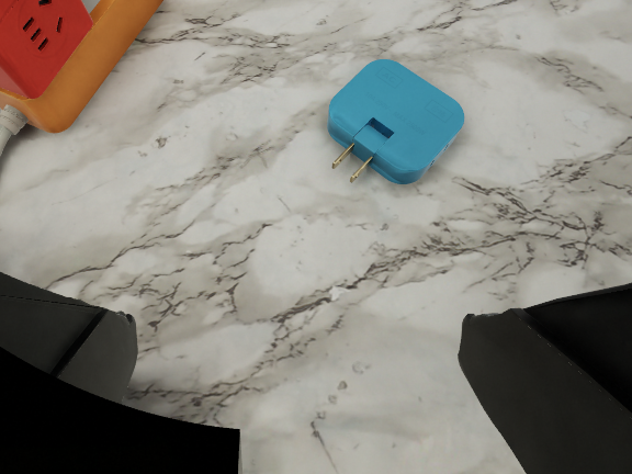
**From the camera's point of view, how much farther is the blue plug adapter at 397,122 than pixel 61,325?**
Roughly 167 mm farther from the camera.

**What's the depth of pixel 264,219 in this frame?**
Depth: 235 mm.

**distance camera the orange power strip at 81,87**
I'd say 245 mm.

